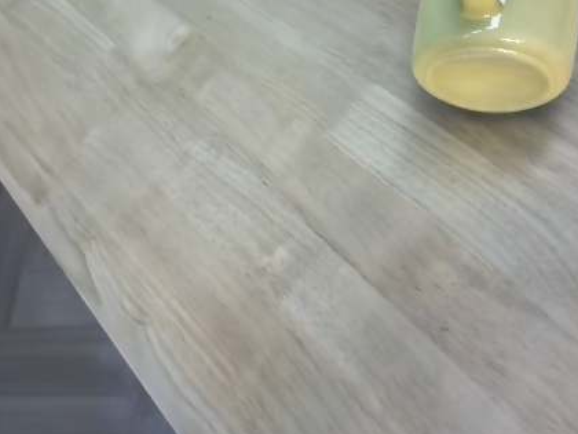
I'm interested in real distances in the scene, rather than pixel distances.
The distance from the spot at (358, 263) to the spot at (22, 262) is 1.235 meters.
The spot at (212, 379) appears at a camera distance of 0.328 meters.
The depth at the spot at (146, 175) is 0.398 meters.
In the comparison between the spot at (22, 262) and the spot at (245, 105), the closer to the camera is the spot at (245, 105).
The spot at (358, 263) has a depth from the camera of 0.318 meters.
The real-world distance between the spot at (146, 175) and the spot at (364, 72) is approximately 0.172 meters.
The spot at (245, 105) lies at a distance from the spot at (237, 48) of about 0.053 meters.
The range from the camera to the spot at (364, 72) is 0.362 meters.
